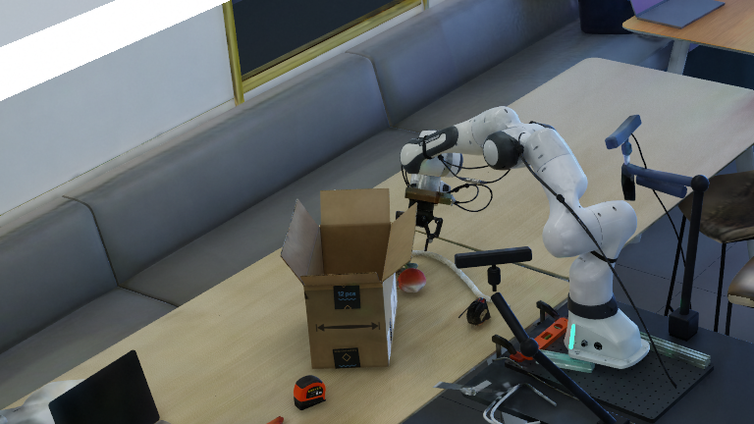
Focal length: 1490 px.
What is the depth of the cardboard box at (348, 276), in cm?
431.2
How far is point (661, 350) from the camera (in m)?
3.890
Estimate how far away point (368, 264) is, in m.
4.238
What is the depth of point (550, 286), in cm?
432.6
